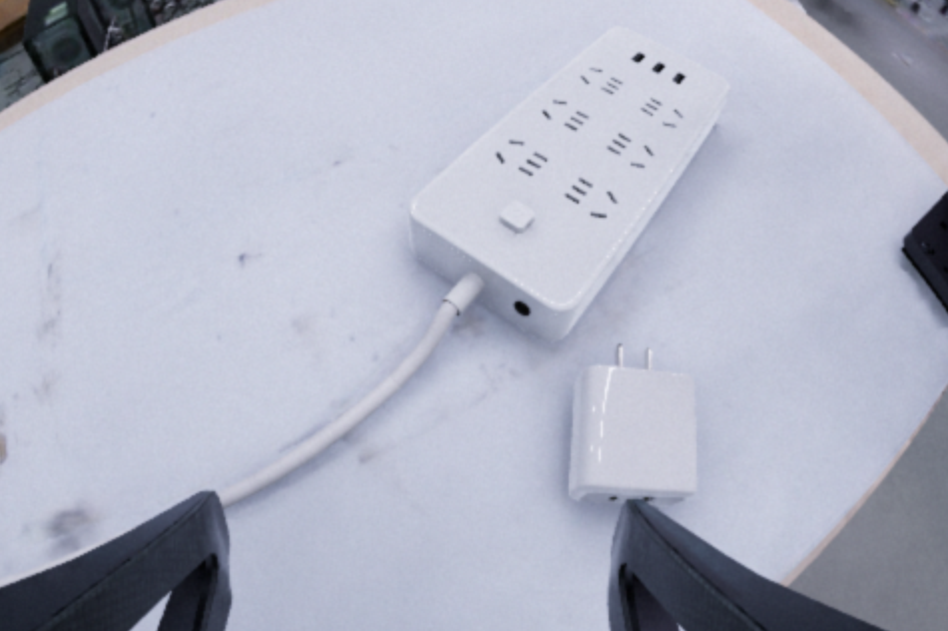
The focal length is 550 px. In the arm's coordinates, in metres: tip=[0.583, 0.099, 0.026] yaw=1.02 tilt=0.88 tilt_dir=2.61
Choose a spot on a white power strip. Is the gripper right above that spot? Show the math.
White power strip: at (581, 186)
Going straight down, the gripper lands at: (429, 560)
Error right in the image ≈ 0.069 m
Error up in the image ≈ 0.156 m
Image right, in the arm's axes = (cos(yaw), sin(yaw)) = (cos(1.02), sin(1.02)) = (0.523, 0.852)
Image up, in the arm's axes = (-sin(yaw), cos(yaw)) = (-0.852, 0.523)
Move = error right × image right + error up × image up = 0.069 × (0.523, 0.852) + 0.156 × (-0.852, 0.523) = (-0.097, 0.140) m
New position = tip + move = (0.583, 0.099) + (-0.097, 0.140) = (0.486, 0.239) m
Distance to move = √((-0.097)² + 0.140²) = 0.170 m
Lined up (within 0.02 m)? 0.170 ≥ 0.02, so no
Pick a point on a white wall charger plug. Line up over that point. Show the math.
White wall charger plug: at (637, 408)
Going straight down, the gripper lands at: (429, 560)
Error right in the image ≈ 0.078 m
Error up in the image ≈ 0.051 m
Image right, in the arm's axes = (cos(yaw), sin(yaw)) = (cos(1.02), sin(1.02)) = (0.523, 0.852)
Image up, in the arm's axes = (-sin(yaw), cos(yaw)) = (-0.852, 0.523)
Move = error right × image right + error up × image up = 0.078 × (0.523, 0.852) + 0.051 × (-0.852, 0.523) = (-0.003, 0.093) m
New position = tip + move = (0.583, 0.099) + (-0.003, 0.093) = (0.580, 0.192) m
Distance to move = √((-0.003)² + 0.093²) = 0.093 m
Lined up before the move (within 0.02 m)? 0.093 ≥ 0.02, so no
